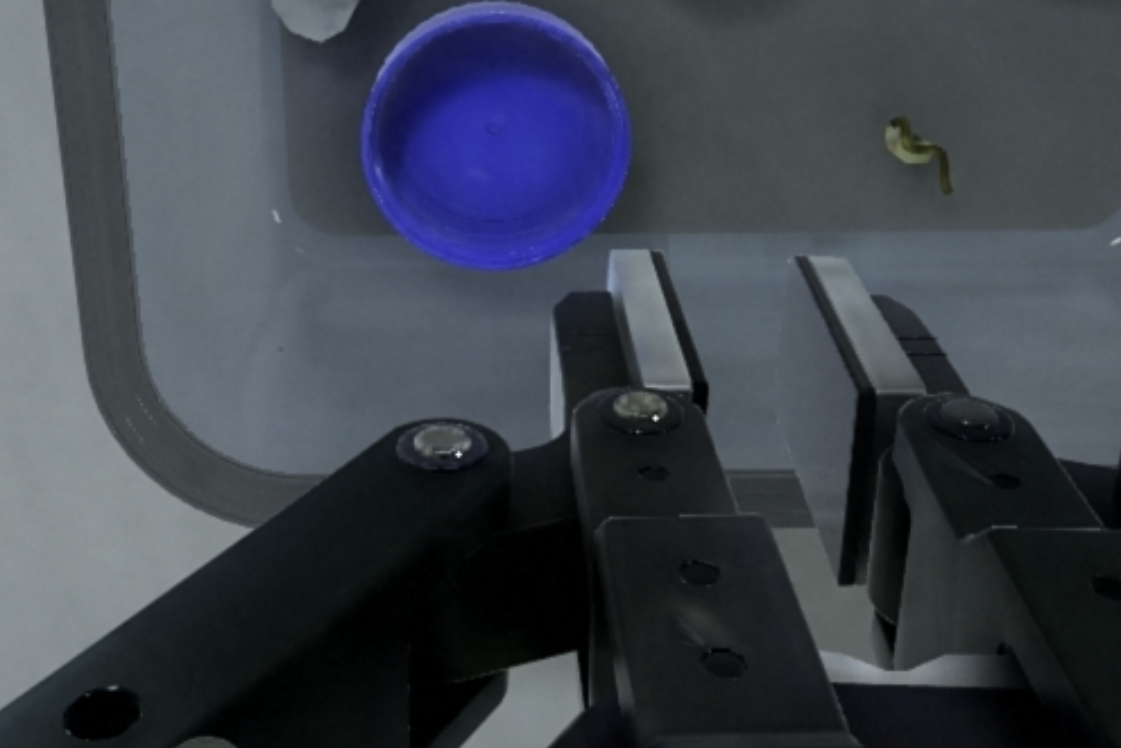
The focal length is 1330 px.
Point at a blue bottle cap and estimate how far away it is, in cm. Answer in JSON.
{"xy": [506, 143], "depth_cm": 20.6}
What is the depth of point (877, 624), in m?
0.125
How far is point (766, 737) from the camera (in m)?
0.073
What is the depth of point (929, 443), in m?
0.115
